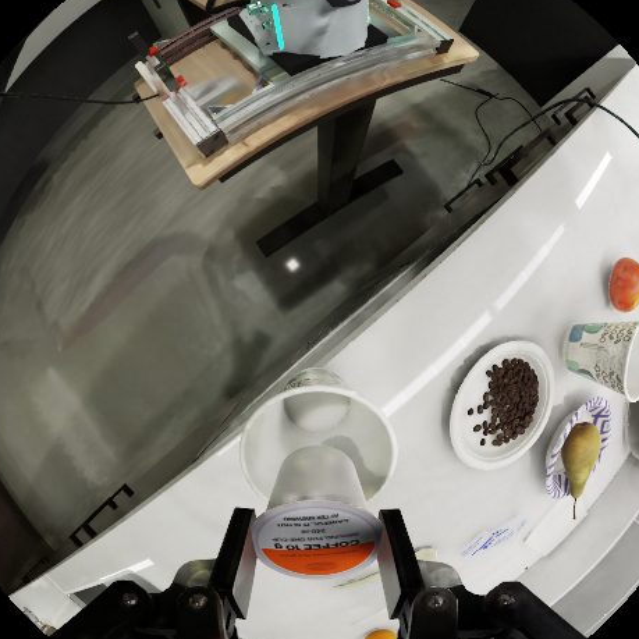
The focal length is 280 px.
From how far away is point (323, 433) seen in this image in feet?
0.806

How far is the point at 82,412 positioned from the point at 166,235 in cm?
107.2

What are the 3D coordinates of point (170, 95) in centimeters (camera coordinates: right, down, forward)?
(-22.5, -34.2, 29.5)

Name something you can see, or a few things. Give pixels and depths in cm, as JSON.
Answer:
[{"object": "white plate", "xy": [465, 451], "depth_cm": 24.8}, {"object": "paper cup", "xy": [618, 371], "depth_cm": 15.9}, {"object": "coffee pod", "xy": [300, 543], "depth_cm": 7.7}, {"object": "wipe packet", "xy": [478, 547], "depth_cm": 26.8}, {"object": "green pear", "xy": [578, 457], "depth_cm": 21.5}]

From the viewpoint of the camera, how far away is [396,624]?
0.915 ft

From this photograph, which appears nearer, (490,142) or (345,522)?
(345,522)

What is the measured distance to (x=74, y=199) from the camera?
3.497ft

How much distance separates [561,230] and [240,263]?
3.482 ft

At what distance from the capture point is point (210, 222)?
3.591ft

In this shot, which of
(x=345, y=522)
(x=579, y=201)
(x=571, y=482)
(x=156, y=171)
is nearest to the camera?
(x=345, y=522)

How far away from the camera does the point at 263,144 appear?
0.338 meters

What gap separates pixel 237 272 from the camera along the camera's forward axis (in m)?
1.106

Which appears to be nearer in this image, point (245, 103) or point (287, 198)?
point (245, 103)

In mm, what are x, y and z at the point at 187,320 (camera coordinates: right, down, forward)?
(-557, 4, 1109)

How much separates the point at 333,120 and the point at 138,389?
130.5cm

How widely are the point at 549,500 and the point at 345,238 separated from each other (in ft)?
3.483

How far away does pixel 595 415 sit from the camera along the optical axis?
0.253 metres

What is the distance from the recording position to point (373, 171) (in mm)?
957
